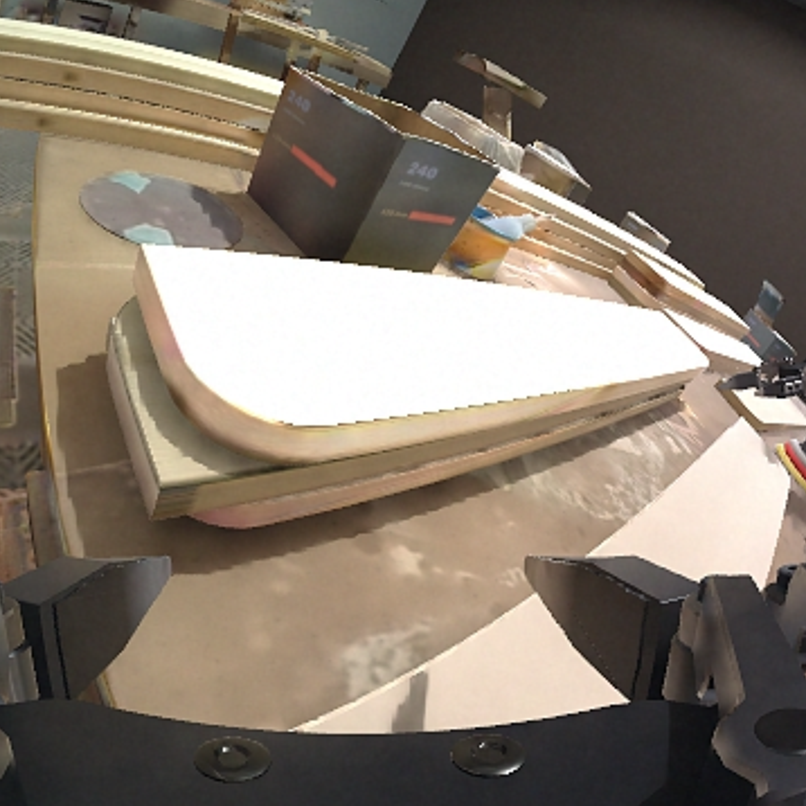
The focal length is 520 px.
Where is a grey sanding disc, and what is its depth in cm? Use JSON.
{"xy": [158, 210], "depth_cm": 33.2}
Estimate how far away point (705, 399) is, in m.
0.589
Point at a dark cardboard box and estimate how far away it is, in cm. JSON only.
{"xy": [320, 154], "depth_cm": 34.6}
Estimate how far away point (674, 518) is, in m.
0.237
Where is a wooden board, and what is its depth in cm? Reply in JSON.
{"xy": [187, 487], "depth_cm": 14.1}
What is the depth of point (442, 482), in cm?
24.6
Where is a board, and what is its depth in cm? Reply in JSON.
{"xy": [352, 354], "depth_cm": 19.2}
